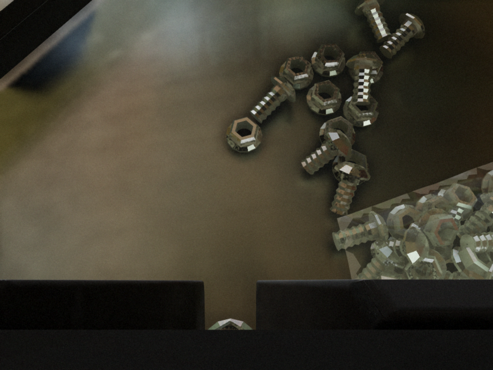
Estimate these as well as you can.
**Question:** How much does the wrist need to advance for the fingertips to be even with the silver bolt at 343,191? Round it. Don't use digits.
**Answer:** Five centimetres

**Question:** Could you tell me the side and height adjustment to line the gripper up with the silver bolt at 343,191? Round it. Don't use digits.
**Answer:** Three centimetres to the right; one centimetre up

